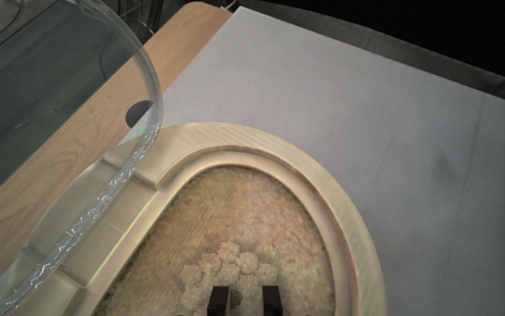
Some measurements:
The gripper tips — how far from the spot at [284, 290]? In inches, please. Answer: Measured at the fingertips, my distance to the spot at [284, 290] is 1.0in.
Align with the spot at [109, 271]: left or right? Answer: To reach the spot at [109, 271], the hand has to go left.
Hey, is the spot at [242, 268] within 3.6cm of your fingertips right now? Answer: Yes
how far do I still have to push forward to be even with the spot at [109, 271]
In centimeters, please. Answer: Depth-wise, along the approach, the spot at [109, 271] lies in front of the fingers by 0.9cm.
